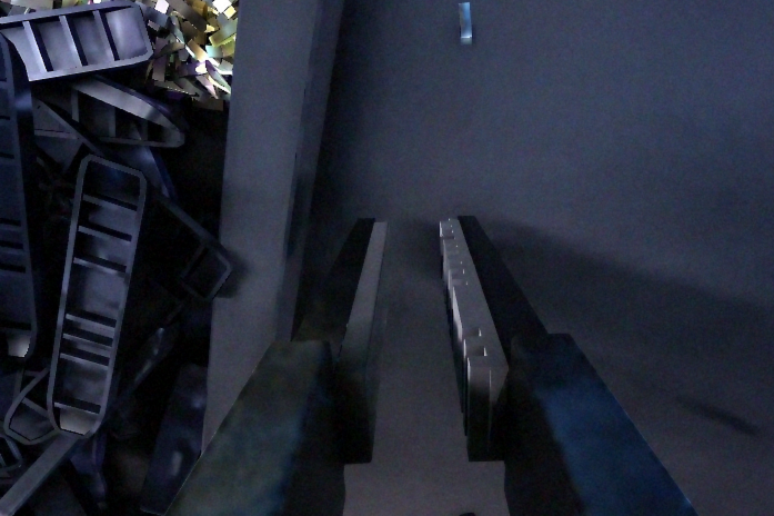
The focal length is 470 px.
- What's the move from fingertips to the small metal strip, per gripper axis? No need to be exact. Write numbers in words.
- Right by one centimetre, up by four centimetres and forward by two centimetres
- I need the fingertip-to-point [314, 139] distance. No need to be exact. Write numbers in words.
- Three centimetres
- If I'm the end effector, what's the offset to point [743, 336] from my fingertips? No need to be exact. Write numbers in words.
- Right by nine centimetres, down by three centimetres and forward by two centimetres
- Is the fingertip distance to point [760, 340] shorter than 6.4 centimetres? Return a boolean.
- False
